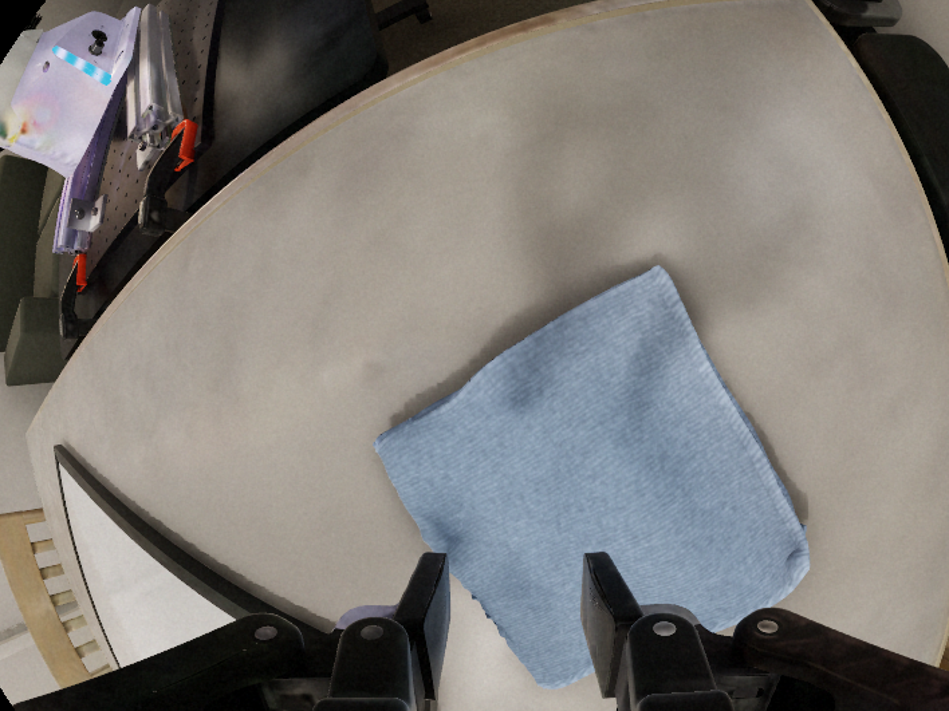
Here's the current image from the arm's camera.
[request] For the fingertips to meet the spot at (x=585, y=251), what sideways, vertical and forward/back shift is required? Use inches. Just the number. Positive means left and down and forward.
[reply] (-1.2, -4.3, 2.2)
[request] What's the sideways correction so the jaws line up with the spot at (x=721, y=287)? Use inches. Just the number. Positive means left.
[reply] -3.3
[request] Tell me whether the spot at (x=748, y=67) sits left of the fingers.
[reply] No
[request] What's the camera depth reading for the spot at (x=748, y=67)? Use inches. Just the number.
[reply] 5.3
[request] Estimate how far from the lens the spot at (x=721, y=287) is. Use inches. Just the number.
[reply] 5.8
